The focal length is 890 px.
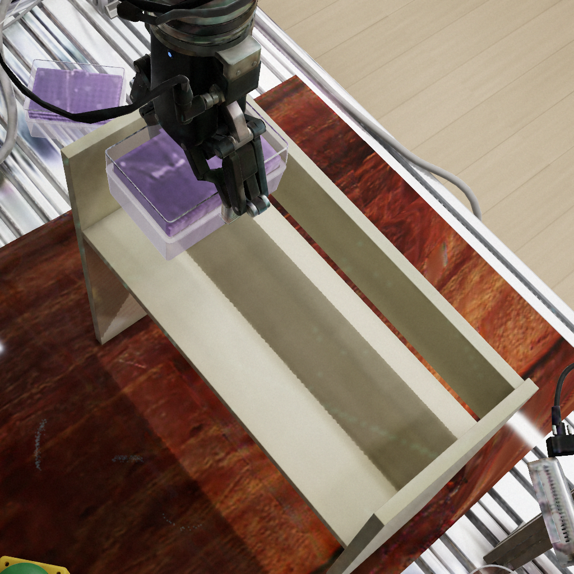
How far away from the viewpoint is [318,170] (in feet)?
2.506

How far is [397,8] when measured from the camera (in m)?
2.422

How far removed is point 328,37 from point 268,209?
1586 mm

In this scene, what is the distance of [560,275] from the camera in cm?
208.4

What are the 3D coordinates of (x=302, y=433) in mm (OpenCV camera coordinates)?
(14, 127, 776)

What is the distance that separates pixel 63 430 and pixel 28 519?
0.106 m

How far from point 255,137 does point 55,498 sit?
545 millimetres

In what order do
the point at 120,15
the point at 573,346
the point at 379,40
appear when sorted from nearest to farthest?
the point at 120,15 → the point at 573,346 → the point at 379,40

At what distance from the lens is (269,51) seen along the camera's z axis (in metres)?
1.323

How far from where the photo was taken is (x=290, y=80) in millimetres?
1300

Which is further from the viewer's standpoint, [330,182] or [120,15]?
[330,182]

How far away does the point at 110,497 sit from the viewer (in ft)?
3.270

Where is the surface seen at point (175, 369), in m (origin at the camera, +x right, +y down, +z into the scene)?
(-0.135, 0.100, 1.075)

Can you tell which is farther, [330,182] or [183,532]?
[183,532]

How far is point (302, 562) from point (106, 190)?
0.466m

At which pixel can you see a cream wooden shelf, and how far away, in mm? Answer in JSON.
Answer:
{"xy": [302, 390], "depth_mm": 794}

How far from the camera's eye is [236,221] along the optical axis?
0.867m

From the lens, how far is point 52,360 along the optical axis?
1.063 metres
